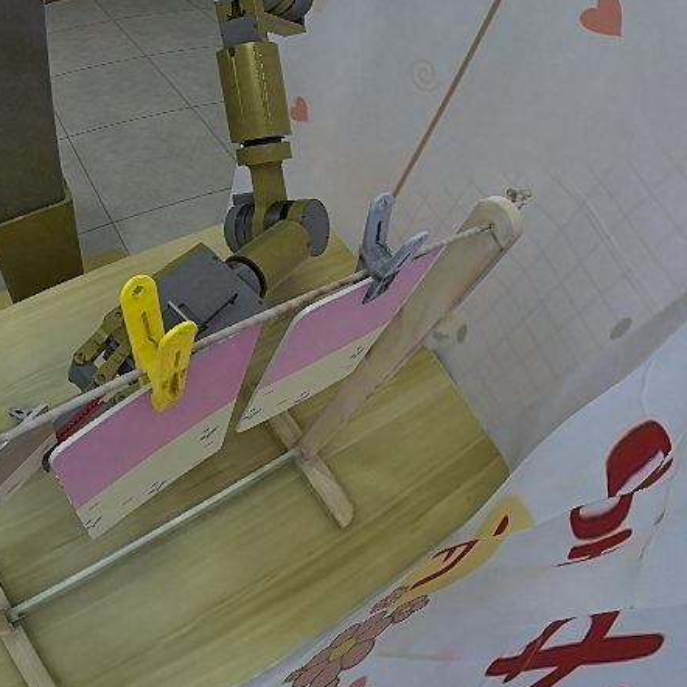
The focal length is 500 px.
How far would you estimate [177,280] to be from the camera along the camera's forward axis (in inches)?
14.27

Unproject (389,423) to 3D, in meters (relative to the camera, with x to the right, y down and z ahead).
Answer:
(0.066, 0.113, 0.700)

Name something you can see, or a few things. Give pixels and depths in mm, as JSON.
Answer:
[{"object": "grey clip", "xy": [381, 268], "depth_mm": 204}, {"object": "yellow clothes clip", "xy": [170, 370], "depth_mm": 146}]

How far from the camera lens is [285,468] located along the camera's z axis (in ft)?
2.018

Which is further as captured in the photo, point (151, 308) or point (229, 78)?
point (229, 78)

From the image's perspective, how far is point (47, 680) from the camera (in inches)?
14.86

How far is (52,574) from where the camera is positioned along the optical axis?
45.0cm

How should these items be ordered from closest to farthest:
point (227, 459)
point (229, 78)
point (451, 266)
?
point (451, 266) < point (229, 78) < point (227, 459)

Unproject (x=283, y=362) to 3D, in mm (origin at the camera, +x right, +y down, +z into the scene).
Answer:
(-28, 9, 230)

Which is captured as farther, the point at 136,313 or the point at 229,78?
the point at 229,78

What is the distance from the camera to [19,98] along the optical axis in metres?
0.454

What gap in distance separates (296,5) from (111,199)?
1432mm

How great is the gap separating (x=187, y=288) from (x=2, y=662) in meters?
0.474

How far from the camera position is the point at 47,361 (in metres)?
0.576

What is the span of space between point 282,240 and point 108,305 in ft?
1.121

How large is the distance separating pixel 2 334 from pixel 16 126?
0.946 ft

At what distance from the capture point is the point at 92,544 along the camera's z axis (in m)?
0.485

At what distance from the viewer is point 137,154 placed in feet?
6.015
